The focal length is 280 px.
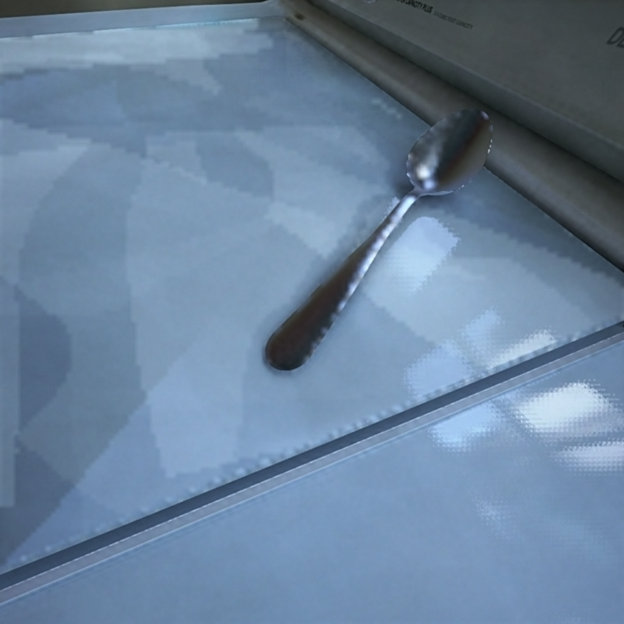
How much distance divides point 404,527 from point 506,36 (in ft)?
0.83

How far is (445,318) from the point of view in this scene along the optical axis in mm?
104

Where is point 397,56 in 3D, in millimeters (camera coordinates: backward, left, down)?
(-260, -78, -234)

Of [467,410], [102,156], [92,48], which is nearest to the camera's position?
[467,410]

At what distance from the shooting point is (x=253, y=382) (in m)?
0.09

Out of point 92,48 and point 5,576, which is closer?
point 5,576

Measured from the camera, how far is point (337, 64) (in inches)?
10.41

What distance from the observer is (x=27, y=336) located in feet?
0.31

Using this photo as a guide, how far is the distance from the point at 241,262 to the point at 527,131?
0.645ft

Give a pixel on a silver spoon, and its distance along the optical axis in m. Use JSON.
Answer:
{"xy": [446, 166], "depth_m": 0.147}

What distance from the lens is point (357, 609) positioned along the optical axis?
0.06 metres

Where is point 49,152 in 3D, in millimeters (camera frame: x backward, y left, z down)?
(-154, 143, -86)

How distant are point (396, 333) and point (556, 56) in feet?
0.58

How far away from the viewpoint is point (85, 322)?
0.322ft

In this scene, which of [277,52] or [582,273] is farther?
[277,52]

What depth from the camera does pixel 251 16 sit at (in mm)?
374

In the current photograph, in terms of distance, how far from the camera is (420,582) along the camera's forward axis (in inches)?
2.59

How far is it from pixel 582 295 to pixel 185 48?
0.36m
